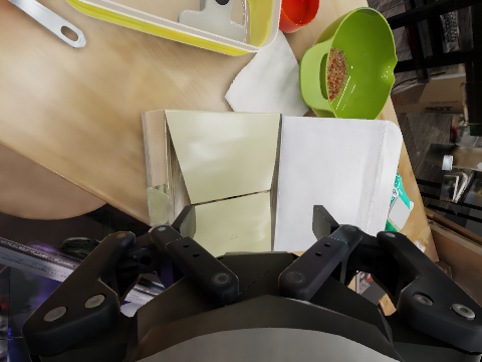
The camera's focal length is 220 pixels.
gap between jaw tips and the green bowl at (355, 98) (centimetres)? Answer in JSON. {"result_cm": 40.4}
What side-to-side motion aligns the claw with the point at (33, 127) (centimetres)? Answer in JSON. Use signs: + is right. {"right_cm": -23.8}
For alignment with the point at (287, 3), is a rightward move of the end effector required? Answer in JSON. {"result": true}
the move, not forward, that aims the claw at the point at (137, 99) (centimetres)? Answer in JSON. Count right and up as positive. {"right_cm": -14.8, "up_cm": 9.5}
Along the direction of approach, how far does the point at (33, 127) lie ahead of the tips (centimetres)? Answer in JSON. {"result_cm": 8.2}
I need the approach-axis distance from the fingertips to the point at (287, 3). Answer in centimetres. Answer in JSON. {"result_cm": 25.2}
